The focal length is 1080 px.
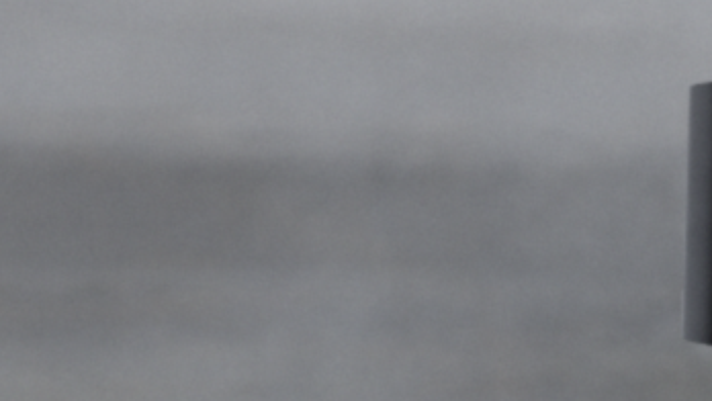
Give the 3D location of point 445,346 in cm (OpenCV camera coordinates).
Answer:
(2.4, 3.9, 28.8)

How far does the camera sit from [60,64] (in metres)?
0.24

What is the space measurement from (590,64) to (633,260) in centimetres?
5.9

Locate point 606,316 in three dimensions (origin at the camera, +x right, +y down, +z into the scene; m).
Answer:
(0.070, 0.032, 0.299)

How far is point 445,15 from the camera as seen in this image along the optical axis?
0.26 m

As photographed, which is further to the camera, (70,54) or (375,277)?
(375,277)

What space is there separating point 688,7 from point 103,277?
6.22 inches

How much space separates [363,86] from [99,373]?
0.09 metres

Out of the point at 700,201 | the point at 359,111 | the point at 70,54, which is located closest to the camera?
the point at 700,201

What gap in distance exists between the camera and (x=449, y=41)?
25.7 cm

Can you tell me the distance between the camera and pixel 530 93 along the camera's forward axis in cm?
26.8

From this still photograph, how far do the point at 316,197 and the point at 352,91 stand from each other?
1.08 inches

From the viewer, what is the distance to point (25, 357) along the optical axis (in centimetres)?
25.7

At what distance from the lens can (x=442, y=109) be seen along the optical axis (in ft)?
0.86

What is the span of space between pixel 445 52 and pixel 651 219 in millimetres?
79

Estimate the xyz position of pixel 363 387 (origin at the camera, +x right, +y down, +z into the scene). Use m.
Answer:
(0.002, 0.050, 0.286)

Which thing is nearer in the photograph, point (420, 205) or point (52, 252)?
point (52, 252)

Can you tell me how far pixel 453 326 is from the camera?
28.6 cm

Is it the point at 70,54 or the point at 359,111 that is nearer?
the point at 70,54

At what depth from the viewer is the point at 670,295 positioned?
303 mm

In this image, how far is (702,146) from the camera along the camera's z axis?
0.303 ft

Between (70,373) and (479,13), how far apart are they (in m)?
0.13

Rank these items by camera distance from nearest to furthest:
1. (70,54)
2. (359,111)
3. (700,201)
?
1. (700,201)
2. (70,54)
3. (359,111)
